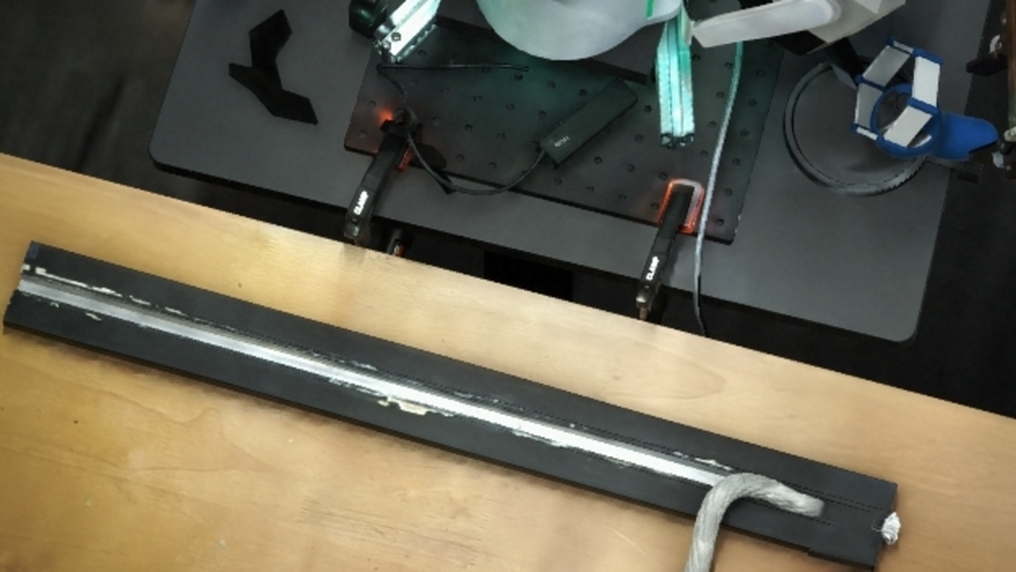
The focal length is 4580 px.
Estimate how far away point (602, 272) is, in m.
3.448
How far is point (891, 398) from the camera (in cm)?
342.3
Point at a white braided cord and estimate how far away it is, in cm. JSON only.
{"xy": [800, 504], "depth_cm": 336.3}
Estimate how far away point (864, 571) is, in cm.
337.1
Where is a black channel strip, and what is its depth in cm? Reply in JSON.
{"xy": [150, 332], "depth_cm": 340.5}
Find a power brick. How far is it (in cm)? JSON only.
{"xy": [601, 103], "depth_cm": 347.1}
